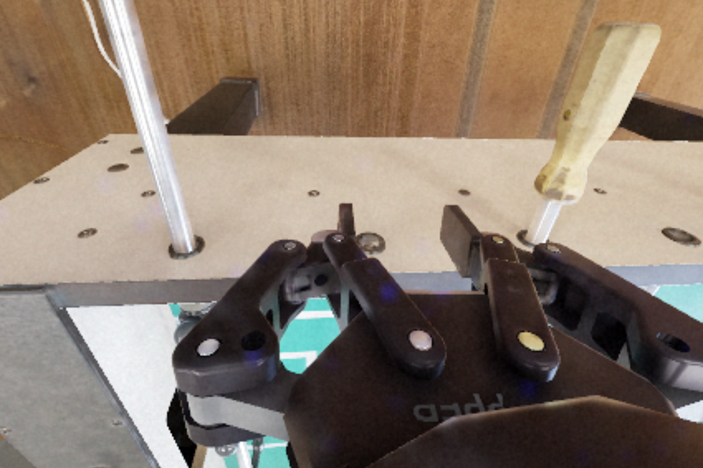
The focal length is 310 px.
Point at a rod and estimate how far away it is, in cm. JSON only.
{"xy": [606, 71], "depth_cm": 19.7}
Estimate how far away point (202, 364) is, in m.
0.068
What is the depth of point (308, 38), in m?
0.922
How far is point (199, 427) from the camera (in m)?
0.074
